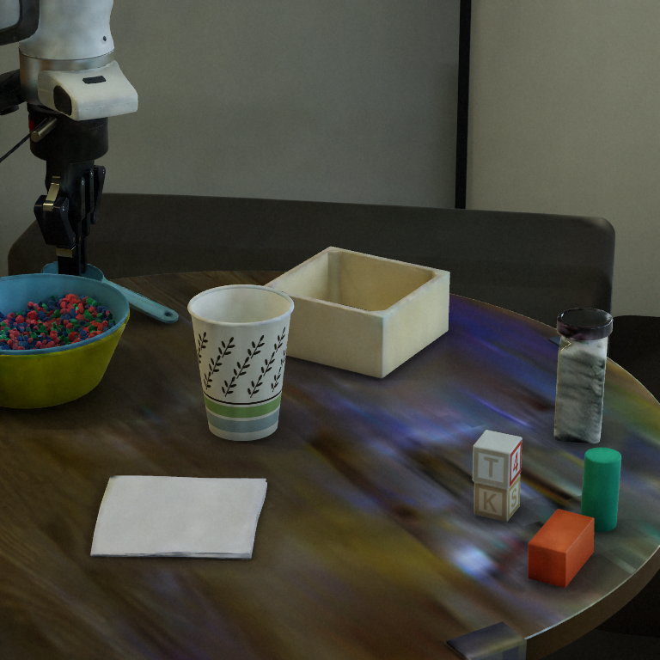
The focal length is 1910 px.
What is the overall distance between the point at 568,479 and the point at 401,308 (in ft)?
0.858

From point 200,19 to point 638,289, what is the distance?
873mm

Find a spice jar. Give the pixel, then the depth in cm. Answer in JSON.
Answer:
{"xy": [587, 378], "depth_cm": 158.9}

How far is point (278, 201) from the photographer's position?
302.9 cm

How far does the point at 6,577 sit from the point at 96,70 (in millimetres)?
544

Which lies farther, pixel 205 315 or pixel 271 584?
pixel 205 315

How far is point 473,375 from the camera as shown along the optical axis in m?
1.738

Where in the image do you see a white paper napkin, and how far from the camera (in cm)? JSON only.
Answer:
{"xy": [142, 506], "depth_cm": 150.1}

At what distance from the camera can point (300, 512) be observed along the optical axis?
1.501 m

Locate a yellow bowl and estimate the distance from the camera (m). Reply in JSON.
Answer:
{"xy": [17, 377], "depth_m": 1.630}

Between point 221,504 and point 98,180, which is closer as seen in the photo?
point 221,504

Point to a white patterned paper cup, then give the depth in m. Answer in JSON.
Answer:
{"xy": [246, 326], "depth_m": 1.559}

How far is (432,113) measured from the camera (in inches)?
125.92

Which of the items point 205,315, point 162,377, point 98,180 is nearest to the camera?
point 205,315

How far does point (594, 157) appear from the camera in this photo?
319.6 cm

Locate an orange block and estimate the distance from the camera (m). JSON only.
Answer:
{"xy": [546, 553], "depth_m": 1.393}

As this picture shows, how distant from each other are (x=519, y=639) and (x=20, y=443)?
0.498 m

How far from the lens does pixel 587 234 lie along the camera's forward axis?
2896 mm

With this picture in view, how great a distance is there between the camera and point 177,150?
3.295 metres

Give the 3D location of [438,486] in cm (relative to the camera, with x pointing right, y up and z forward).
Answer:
(8.8, -12.7, 154.1)

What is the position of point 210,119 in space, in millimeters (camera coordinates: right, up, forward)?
(-203, 359, 3264)

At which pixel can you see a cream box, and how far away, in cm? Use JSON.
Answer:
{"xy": [392, 302], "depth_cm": 184.4}

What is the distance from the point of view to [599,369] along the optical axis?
1.584m
